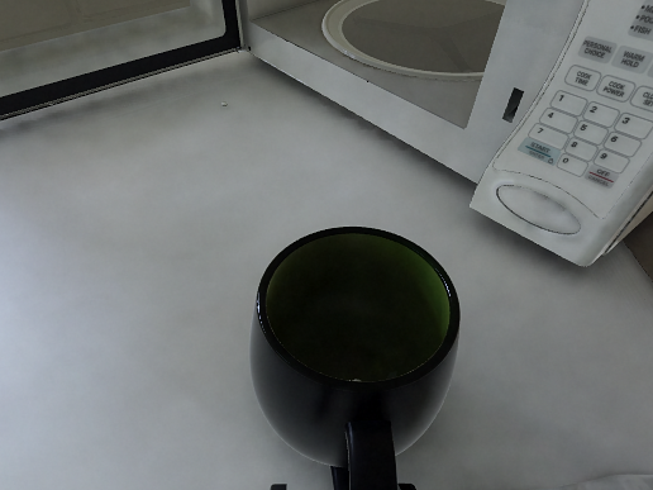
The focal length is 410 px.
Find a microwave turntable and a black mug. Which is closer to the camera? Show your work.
Microwave turntable: at (454, 50), depth ≈ 47.5 cm
Black mug: at (305, 342), depth ≈ 26.5 cm
Comparison: 26.5 < 47.5
Closer to the camera: black mug
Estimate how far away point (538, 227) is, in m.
0.316
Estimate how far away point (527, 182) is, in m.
0.301
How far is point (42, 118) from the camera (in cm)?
49.2
